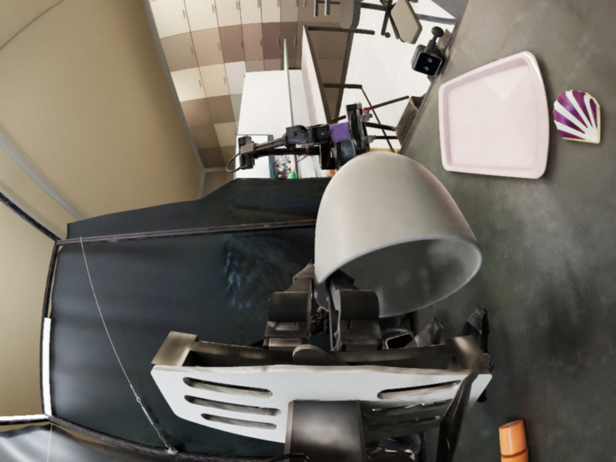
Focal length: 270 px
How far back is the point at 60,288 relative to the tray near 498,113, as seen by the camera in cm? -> 48.1 centimeters
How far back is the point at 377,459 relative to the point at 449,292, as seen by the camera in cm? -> 34.3 centimeters
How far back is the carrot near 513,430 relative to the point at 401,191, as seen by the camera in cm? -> 4.0 centimeters
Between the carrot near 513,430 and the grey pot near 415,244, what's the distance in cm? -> 28.0 centimeters
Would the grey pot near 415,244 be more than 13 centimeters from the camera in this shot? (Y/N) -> Y
